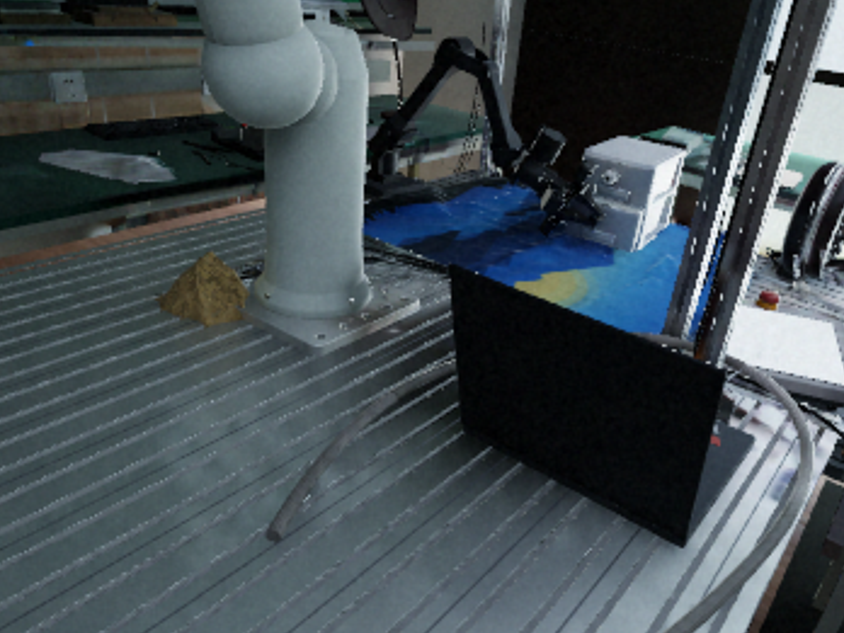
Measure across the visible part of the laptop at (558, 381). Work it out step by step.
Actual size ≈ 34.6 cm
Edge pixels: (453, 326), (733, 475)
Apparent size = sqrt((733 - 453)^2 + (475 - 326)^2) = 317 px
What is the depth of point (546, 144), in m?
1.508
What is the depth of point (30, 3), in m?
1.675
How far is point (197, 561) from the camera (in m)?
0.602
